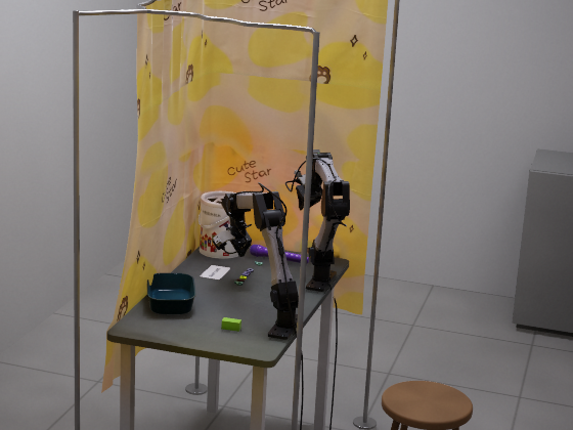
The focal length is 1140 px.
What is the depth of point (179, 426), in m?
4.703
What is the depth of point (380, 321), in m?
5.821
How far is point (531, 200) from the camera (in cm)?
556.1
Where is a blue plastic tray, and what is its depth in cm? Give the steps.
Pixel: (169, 297)
Edges: (147, 293), (195, 293)
Span in the image = 195 - 147 = 48 px
Actual span ~ 17.4 cm
Depth = focal length * actual span / span in the image = 1140 * 17.4 / 48 = 413.2 cm
